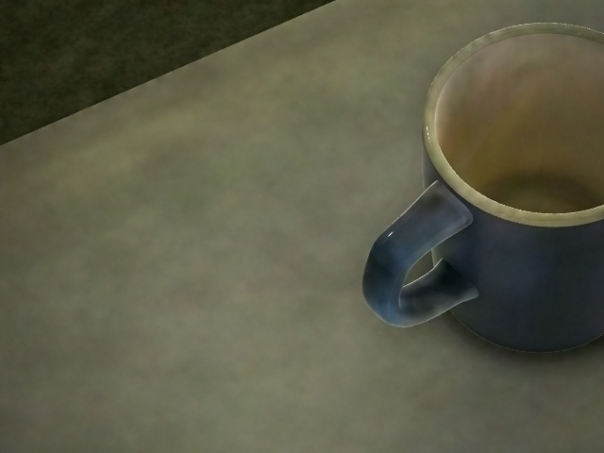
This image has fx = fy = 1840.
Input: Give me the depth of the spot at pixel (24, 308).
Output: 0.493 metres
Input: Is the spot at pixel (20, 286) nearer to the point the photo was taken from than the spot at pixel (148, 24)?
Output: yes
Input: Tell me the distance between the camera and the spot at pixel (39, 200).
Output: 0.512 metres
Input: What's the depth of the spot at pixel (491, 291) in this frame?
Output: 0.451 metres
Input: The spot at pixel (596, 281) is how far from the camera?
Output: 0.444 metres
